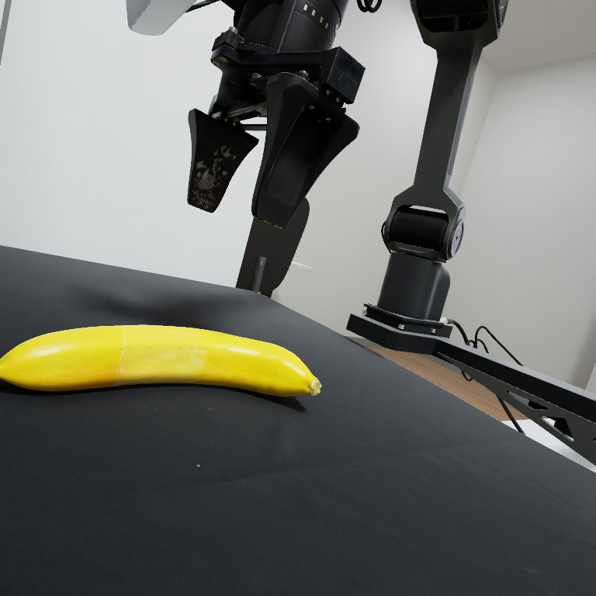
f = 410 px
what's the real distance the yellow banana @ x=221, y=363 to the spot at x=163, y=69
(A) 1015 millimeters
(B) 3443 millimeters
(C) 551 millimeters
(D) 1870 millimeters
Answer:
C
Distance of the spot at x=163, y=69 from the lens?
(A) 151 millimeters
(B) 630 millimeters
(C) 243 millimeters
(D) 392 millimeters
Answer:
B
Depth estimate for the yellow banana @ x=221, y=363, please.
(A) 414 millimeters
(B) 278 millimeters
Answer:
B
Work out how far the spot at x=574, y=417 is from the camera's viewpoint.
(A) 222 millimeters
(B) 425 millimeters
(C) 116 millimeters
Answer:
B
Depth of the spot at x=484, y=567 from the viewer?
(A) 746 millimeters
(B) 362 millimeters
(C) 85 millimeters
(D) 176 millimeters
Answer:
D
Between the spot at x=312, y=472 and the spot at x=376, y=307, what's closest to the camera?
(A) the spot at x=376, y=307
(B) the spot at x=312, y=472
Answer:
B
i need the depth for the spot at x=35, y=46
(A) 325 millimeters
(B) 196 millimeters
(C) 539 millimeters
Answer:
C
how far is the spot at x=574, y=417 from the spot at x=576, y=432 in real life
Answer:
15 millimeters
